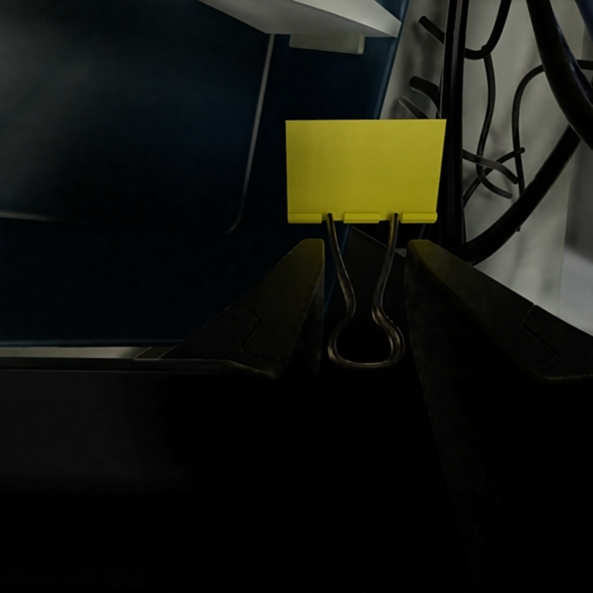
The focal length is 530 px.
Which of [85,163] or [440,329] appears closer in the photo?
[440,329]

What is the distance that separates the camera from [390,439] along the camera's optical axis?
0.514 feet

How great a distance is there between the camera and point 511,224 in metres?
0.25

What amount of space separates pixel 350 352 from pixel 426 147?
9.7 cm

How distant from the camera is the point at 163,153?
233 mm

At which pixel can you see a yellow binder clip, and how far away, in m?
[319, 184], 0.117 m

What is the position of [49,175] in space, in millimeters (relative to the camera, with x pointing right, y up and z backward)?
(-101, 50, -218)

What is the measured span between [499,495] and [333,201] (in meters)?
0.07

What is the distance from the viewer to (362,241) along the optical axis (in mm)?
252

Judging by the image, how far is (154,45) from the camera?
8.48 inches

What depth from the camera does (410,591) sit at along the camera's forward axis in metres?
0.12

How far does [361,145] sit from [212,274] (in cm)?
11.6

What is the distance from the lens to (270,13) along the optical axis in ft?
0.59

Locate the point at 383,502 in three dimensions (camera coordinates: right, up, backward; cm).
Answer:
(2.3, -5.5, -14.2)

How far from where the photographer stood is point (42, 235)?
212 mm

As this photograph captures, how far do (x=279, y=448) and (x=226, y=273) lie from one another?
0.534 feet

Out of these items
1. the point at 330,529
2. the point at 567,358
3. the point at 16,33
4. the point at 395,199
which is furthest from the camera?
the point at 16,33

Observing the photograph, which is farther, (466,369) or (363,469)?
(363,469)
